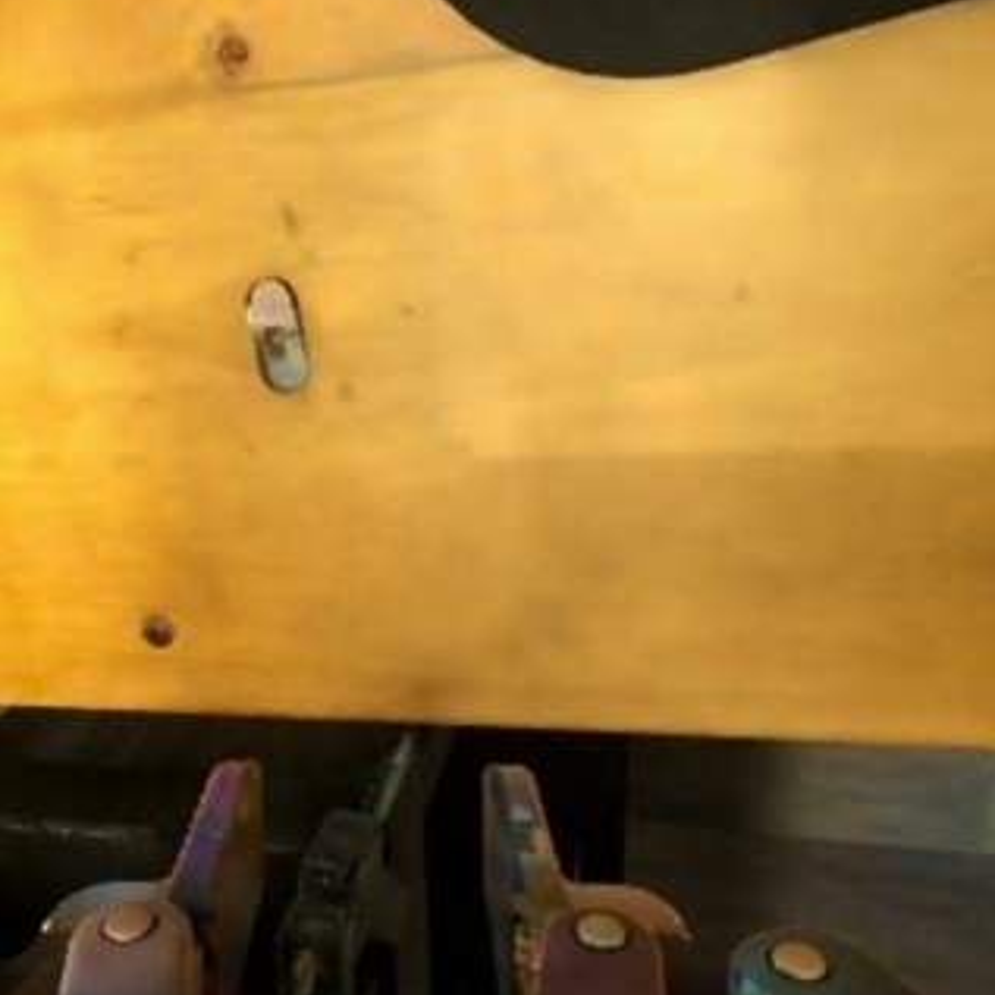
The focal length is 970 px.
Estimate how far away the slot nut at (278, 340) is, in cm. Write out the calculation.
Physical size: about 2.4 cm
Opposite edges: (266, 276), (289, 392)
Size in the image = sqrt((289 - 266)^2 + (392 - 276)^2) = 118 px
Depth = focal length * physical size / size in the image = 970 * 2.4 / 118 = 19.7 cm
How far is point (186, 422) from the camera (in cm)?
22.4
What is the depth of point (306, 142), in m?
0.195
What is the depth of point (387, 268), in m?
0.200
